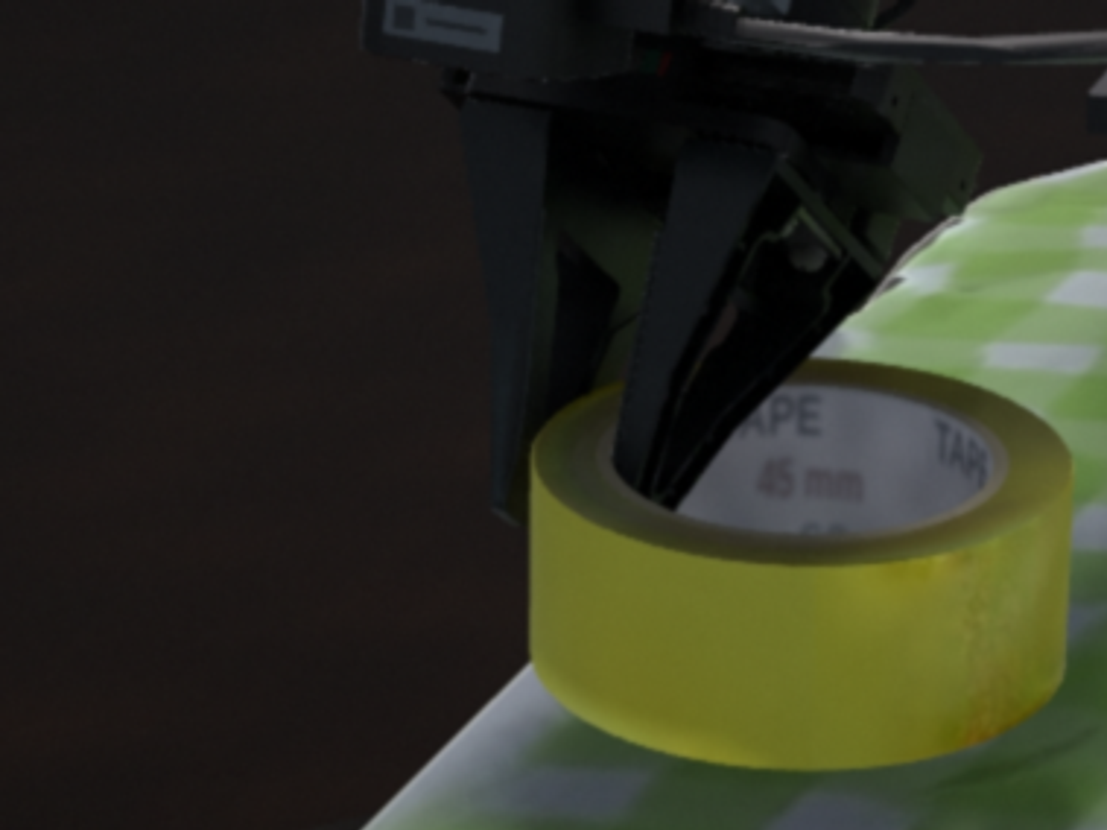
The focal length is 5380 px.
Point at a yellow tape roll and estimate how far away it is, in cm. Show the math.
Position in the image: (769, 632)
Opposite edges: (531, 559), (1068, 568)
Span in the image = √((1068 − 531)² + (568 − 559)²) = 537 px
True span ≈ 10.5 cm
Depth = focal length × true span ÷ span in the image = 5380 × 10.5 ÷ 537 = 105.2 cm
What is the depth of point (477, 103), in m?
1.07
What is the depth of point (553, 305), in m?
1.08
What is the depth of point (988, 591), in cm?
103.5
